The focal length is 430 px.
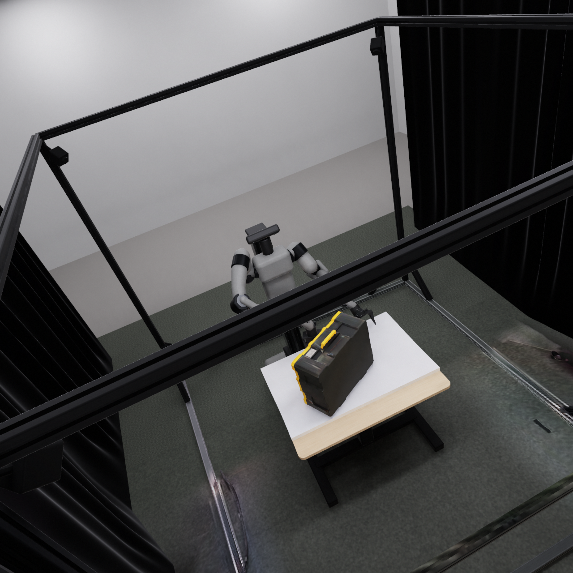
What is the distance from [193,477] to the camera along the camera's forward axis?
2633 mm

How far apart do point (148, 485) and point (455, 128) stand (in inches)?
123.65

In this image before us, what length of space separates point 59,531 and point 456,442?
1.974 m

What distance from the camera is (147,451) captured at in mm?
2870

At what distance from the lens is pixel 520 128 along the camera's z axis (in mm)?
2414

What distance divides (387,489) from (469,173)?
2176 mm

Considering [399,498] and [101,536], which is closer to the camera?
[101,536]

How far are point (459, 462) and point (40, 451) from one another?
2220 millimetres

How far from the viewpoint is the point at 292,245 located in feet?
7.545

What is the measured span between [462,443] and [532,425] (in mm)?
396

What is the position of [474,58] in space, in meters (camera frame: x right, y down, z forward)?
(1.131, -1.371, 2.573)

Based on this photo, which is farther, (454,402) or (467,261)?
(467,261)

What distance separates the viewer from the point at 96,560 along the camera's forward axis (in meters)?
1.464

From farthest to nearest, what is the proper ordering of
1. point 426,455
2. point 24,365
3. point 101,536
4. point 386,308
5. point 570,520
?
point 386,308, point 426,455, point 24,365, point 570,520, point 101,536

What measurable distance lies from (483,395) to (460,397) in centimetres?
13.1

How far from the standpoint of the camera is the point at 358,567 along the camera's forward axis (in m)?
2.037

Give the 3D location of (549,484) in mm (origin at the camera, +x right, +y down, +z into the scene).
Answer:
(1301, 980, 2112)

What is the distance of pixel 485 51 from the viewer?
2459mm

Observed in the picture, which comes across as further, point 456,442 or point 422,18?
point 456,442

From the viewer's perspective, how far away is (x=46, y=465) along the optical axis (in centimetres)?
66.1

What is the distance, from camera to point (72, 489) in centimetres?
170.2

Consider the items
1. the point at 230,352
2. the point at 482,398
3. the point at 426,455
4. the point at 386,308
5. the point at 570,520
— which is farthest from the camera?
the point at 386,308

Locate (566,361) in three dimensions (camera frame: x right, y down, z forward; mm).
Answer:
(1720, 457, 2619)
